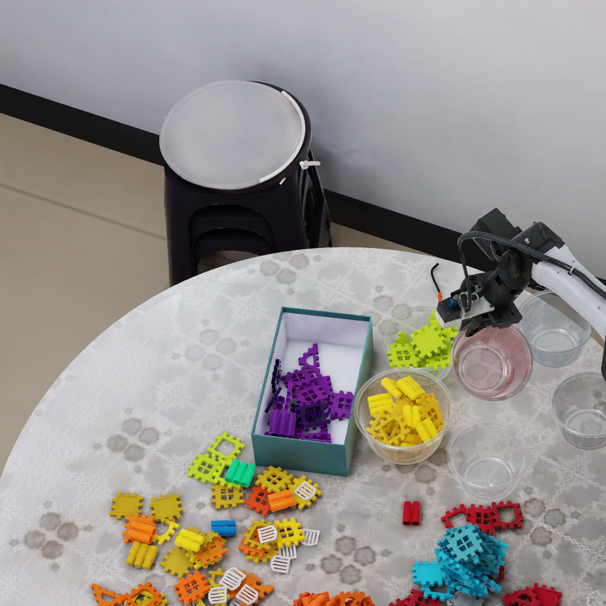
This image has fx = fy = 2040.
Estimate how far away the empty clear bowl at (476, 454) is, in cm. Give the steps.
Real size ≈ 13.8 cm
Edges: (460, 485), (517, 428)
Apparent size = √((517 − 460)² + (485 − 428)²) = 81 px
Depth = focal length × real size / apparent size = 2040 × 13.8 / 81 = 347.6 cm
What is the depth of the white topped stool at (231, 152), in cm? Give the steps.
Real size ≈ 37.3 cm
Edges: (218, 81), (250, 252)
Apparent size = √((250 − 218)² + (252 − 81)²) = 174 px
Depth = focal length × real size / apparent size = 2040 × 37.3 / 174 = 437.3 cm
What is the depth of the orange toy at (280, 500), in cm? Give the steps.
Real size ≈ 4.0 cm
Edges: (269, 503), (292, 497)
Apparent size = √((292 − 269)² + (503 − 497)²) = 24 px
Depth = focal length × real size / apparent size = 2040 × 4.0 / 24 = 340.0 cm
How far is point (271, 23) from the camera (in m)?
4.446
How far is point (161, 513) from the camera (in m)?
3.524
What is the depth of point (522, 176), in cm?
444.6
